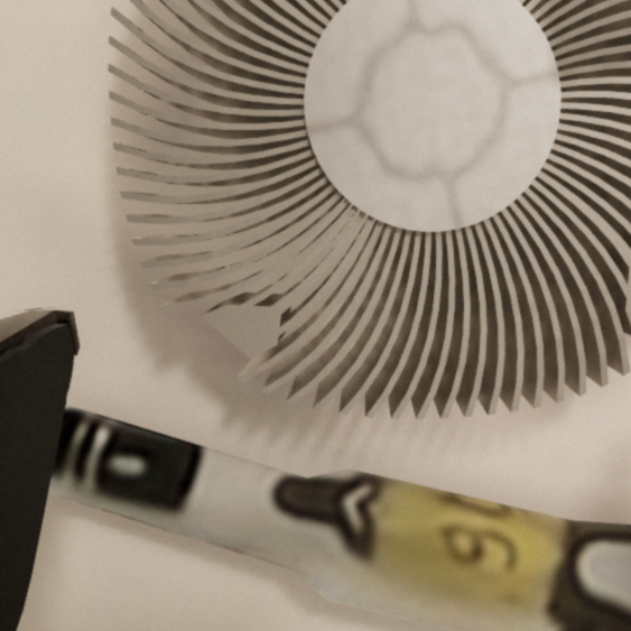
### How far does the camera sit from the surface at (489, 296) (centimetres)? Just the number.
13.2

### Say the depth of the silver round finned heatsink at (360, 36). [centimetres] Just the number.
12.2

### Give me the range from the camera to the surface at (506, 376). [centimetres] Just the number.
13.6

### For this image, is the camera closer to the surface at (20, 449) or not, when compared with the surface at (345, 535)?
Yes.

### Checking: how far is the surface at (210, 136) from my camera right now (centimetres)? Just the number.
14.4

